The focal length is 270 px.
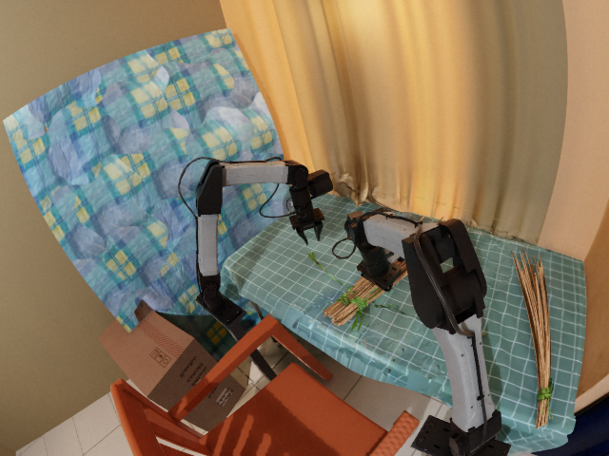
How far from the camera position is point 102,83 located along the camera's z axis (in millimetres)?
690

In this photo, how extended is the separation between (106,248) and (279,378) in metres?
0.818

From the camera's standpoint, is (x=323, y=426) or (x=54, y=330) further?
(x=54, y=330)

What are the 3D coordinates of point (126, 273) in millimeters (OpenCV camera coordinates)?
(-749, 190, 933)

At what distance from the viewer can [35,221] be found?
0.752 m

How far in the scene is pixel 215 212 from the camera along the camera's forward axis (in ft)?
2.120

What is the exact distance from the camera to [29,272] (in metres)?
0.764

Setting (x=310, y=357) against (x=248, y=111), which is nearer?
(x=310, y=357)

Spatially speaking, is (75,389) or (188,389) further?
(75,389)

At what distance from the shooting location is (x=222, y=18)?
3.301ft

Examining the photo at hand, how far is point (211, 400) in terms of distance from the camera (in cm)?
95.1

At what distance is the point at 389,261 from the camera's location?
635 millimetres

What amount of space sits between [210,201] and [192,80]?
653 millimetres

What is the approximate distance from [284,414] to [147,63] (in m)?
1.340

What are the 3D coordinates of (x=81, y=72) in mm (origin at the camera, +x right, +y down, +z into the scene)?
(-943, -657, 703)

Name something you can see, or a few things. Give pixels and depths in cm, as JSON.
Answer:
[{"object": "brown cardboard box", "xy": [118, 328], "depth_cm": 97.4}, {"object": "orange chair", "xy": [284, 403], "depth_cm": 68.3}]

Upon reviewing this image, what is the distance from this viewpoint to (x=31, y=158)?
56.2 centimetres

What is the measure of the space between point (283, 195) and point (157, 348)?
3.026 ft
